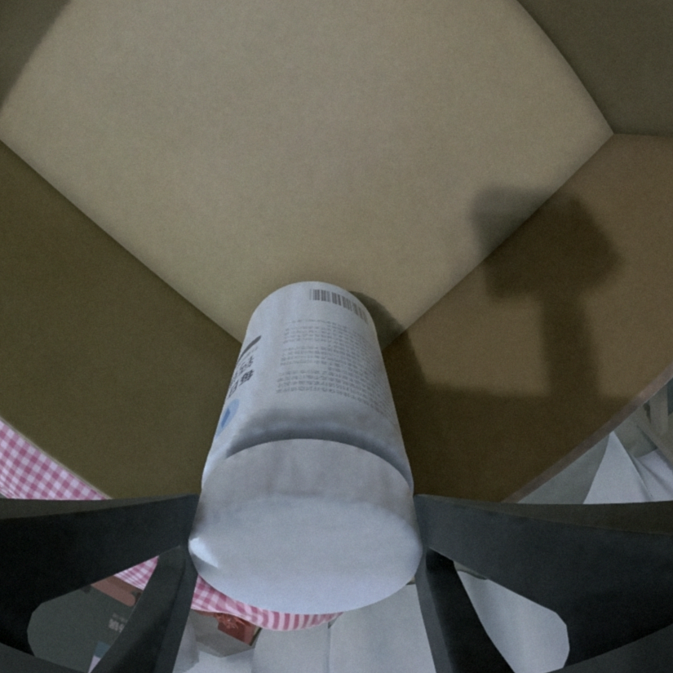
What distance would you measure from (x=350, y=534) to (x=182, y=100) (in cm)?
15.9

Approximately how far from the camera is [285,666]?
0.931 m

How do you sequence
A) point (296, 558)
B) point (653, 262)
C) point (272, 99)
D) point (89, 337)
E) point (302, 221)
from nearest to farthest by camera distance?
1. point (296, 558)
2. point (653, 262)
3. point (89, 337)
4. point (272, 99)
5. point (302, 221)

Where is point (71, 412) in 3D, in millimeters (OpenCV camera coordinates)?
(-73, 21, 98)

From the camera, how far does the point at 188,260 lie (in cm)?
17.0

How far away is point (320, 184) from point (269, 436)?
11.0cm

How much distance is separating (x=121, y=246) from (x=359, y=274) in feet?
0.343

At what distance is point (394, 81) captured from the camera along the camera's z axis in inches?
5.49

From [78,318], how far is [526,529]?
0.137 m

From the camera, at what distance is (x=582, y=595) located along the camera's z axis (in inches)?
1.12

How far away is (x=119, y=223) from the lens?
0.525 feet

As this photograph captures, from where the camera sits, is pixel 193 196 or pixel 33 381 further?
pixel 193 196

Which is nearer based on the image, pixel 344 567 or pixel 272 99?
pixel 344 567

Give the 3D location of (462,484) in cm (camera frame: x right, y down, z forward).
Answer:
(3.5, 4.0, 10.7)

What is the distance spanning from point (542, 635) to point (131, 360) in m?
1.050

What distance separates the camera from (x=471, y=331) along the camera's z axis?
149 millimetres

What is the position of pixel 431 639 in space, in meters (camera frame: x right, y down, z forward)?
(0.019, 0.057, 0.064)

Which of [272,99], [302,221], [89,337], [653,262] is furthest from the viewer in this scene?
[302,221]

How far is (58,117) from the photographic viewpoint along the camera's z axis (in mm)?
136

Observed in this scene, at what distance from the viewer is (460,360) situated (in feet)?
0.471

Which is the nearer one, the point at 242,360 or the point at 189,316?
the point at 242,360

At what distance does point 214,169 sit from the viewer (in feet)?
0.501

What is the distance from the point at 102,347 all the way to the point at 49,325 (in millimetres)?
20
